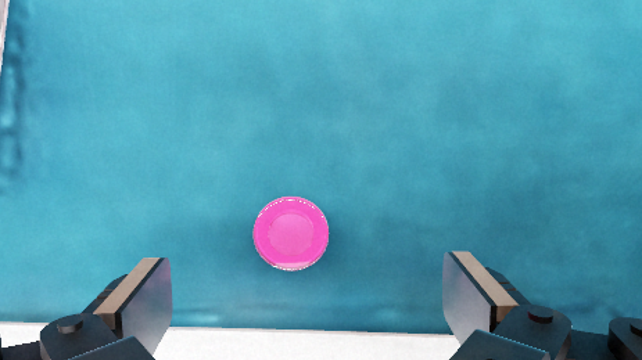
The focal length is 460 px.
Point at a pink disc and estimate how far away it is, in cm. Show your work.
Position in the image: (284, 219)
Edges: (291, 196), (291, 271)
Apparent span = 271 - 196 = 75 px
True span: about 3.0 cm
Depth = focal length * true span / apparent span = 460 * 3.0 / 75 = 18.4 cm
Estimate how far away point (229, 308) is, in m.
0.193
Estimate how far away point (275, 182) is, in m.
0.184
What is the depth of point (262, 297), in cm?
19.2
